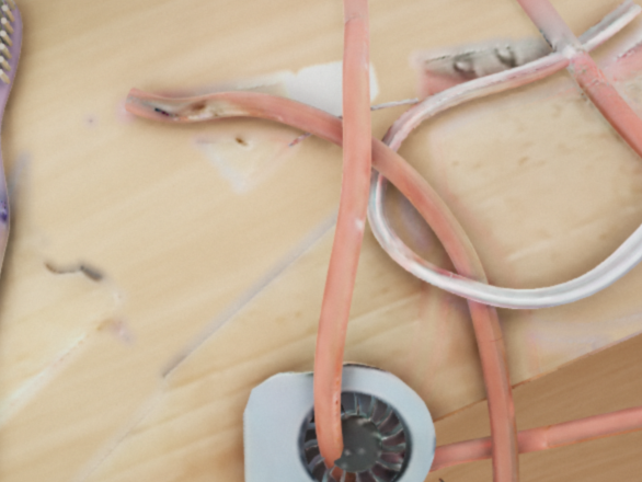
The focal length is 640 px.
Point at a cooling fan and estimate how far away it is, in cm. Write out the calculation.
Location: (373, 417)
Endpoints: (243, 413), (424, 478)
Span in pixels = √((424 - 243)² + (478 - 413)²) = 192 px
Real span ≈ 5.8 cm
Distance = focal length × real span / span in pixels = 640 × 5.8 / 192 = 19.3 cm
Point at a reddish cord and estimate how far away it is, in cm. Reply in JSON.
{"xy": [501, 412], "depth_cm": 19.9}
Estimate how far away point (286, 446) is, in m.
0.19
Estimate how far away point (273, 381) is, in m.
0.19
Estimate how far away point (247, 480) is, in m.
0.19
